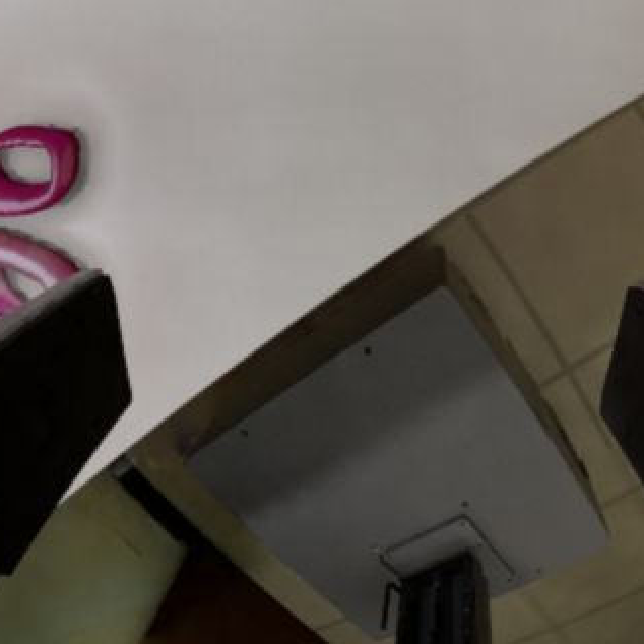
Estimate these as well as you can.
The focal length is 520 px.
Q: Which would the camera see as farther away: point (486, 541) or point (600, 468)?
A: Point (600, 468)
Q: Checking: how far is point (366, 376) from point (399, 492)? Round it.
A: 21 cm
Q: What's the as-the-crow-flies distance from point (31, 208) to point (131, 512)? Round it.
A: 125 cm
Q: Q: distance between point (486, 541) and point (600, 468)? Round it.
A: 46 cm
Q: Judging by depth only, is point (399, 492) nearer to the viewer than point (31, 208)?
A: Nope
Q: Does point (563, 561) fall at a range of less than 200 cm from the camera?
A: Yep
